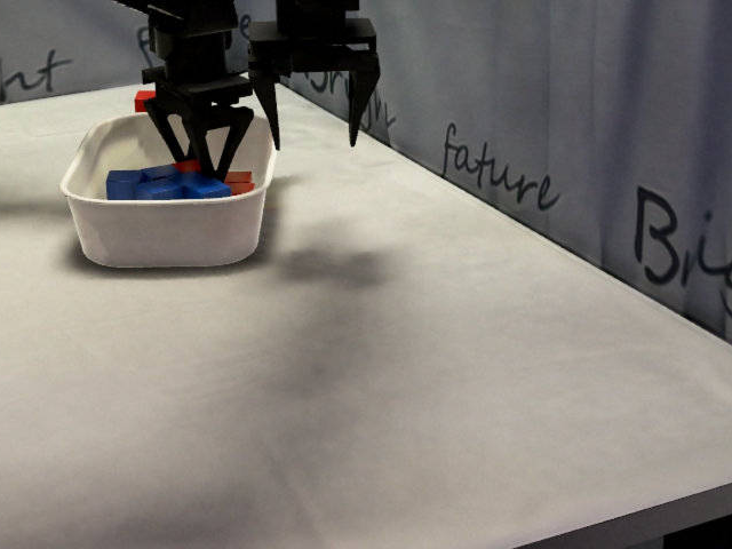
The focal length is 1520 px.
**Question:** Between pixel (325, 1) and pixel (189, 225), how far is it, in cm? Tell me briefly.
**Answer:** The distance of pixel (189, 225) from pixel (325, 1) is about 23 cm.

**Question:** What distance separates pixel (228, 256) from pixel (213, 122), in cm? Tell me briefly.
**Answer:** The distance of pixel (228, 256) from pixel (213, 122) is about 15 cm.

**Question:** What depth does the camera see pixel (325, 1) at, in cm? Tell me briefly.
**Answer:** Pixel (325, 1) appears at a camera distance of 121 cm.

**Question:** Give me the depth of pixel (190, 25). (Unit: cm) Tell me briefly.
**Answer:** The camera is separated from pixel (190, 25) by 136 cm.

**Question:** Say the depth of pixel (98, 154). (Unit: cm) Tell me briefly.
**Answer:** The camera is separated from pixel (98, 154) by 146 cm.

